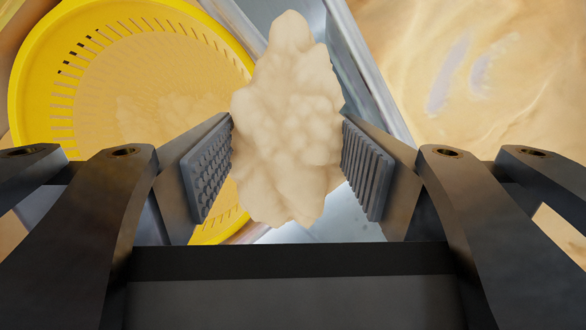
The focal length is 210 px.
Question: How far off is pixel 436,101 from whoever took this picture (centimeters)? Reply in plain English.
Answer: The distance between the lens and pixel 436,101 is 28.7 cm.

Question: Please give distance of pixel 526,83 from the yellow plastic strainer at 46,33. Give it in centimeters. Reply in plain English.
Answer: The distance separating pixel 526,83 and the yellow plastic strainer at 46,33 is roughly 48.3 cm.

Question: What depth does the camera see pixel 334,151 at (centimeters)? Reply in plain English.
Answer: The z-distance from the camera to pixel 334,151 is 9.4 cm.

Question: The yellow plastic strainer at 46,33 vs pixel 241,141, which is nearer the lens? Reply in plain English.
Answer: Of the yellow plastic strainer at 46,33 and pixel 241,141, the lower depth value goes to pixel 241,141.

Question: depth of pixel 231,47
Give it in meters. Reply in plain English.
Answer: Measured from the camera, pixel 231,47 is 0.163 m away.

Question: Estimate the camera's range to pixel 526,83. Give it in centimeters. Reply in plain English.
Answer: Pixel 526,83 is at a depth of 24.9 cm.

